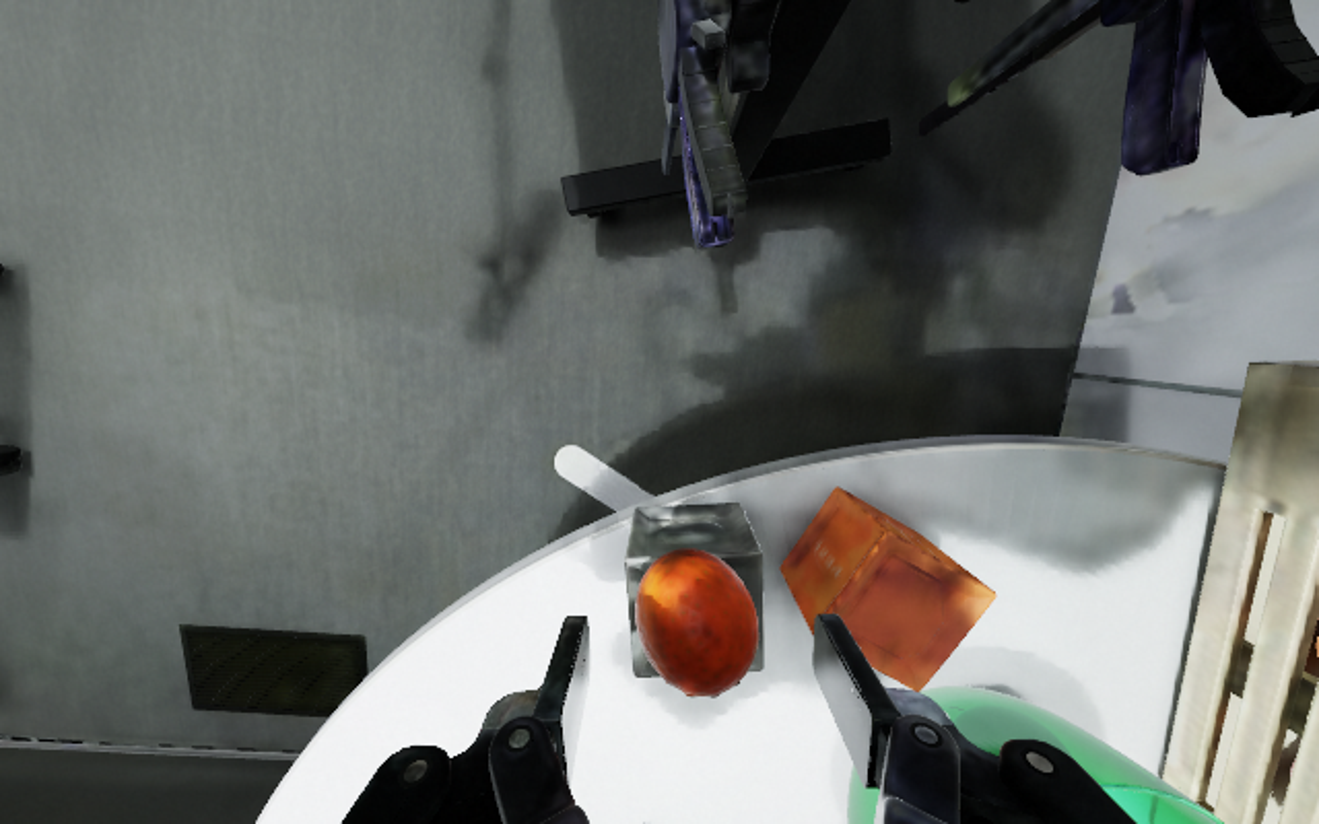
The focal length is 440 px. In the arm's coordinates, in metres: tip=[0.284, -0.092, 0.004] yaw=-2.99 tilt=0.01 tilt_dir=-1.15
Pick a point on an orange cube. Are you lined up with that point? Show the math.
Orange cube: at (911, 637)
Going straight down, the gripper lands at: (693, 573)
Gap right in the image ≈ 0.091 m
Gap up in the image ≈ -0.030 m
Image right, in the arm's axes = (cos(yaw), sin(yaw)) = (cos(-2.99), sin(-2.99)) = (-0.989, -0.151)
Image up, in the arm's axes = (-sin(yaw), cos(yaw)) = (0.151, -0.989)
Move = gap right × image right + gap up × image up = 0.091 × (-0.989, -0.151) + (-0.030) × (0.151, -0.989) = (-0.095, 0.016) m
Target = tip + move = (0.284, -0.092) + (-0.095, 0.016) = (0.189, -0.076) m
Length of the move = √((-0.095)² + 0.016²) = 0.096 m
Lined up (within 0.02 m)? 0.096 ≥ 0.02, so no
